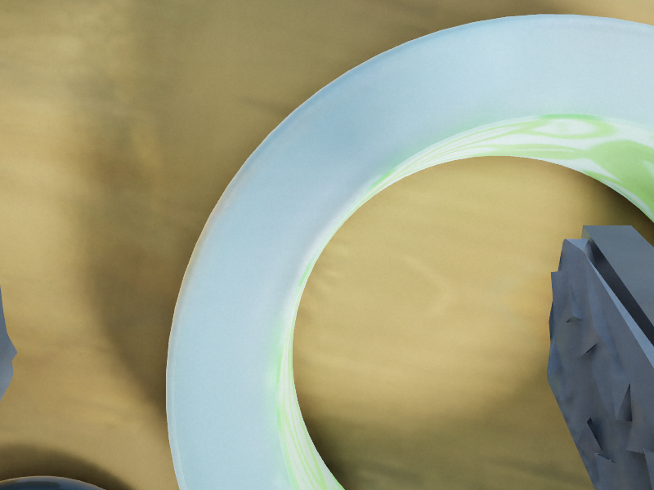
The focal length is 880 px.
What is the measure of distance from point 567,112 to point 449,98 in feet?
0.05

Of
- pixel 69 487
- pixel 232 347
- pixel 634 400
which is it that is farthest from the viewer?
pixel 69 487

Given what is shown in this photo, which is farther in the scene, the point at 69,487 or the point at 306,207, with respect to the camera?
the point at 69,487

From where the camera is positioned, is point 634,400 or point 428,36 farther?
point 428,36

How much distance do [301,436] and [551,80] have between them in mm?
70

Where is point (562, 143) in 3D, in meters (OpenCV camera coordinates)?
(0.038, -0.016, 0.142)

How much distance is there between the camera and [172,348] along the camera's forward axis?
0.385ft

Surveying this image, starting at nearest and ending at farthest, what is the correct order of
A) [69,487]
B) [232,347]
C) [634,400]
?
[634,400], [232,347], [69,487]

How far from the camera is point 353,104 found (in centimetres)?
11.7

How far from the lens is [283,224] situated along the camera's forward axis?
0.12 meters

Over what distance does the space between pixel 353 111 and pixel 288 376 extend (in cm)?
5.0

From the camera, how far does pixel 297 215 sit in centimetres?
11.7

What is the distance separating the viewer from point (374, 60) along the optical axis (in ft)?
0.39

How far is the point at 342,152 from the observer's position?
0.385ft

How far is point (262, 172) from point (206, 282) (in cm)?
1.6

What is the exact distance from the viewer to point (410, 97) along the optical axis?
0.12 meters

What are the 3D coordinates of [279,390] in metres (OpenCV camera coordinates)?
(-0.006, 0.019, 0.117)

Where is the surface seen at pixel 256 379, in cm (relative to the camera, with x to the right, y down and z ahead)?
(-0.9, 1.8, 11.6)

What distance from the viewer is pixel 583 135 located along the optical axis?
5.19 inches

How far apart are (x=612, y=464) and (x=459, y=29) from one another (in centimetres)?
7.0

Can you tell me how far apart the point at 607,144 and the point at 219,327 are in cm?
6.5

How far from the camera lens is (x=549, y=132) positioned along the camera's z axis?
133 mm
